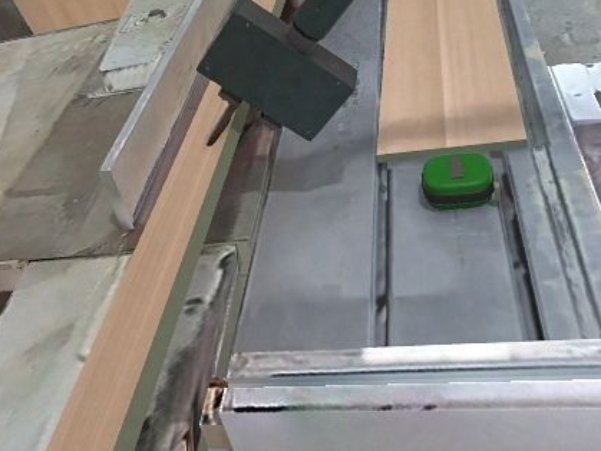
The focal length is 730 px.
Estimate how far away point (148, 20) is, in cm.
139.4
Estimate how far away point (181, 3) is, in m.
1.439
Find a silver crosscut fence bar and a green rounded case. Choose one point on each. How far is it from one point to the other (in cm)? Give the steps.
Silver crosscut fence bar: at (519, 394), depth ≈ 50.9 cm
Green rounded case: at (459, 188), depth ≈ 76.2 cm
Gap in the image plane ≈ 15.4 cm
Depth gap = 76.2 - 50.9 = 25.3 cm
Distance = sqrt(gap in the image plane^2 + depth gap^2) = sqrt(15.4^2 + 25.3^2) = 29.6 cm
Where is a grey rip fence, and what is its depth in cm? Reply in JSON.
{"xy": [191, 7], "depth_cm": 126.1}
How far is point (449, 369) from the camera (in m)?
0.541
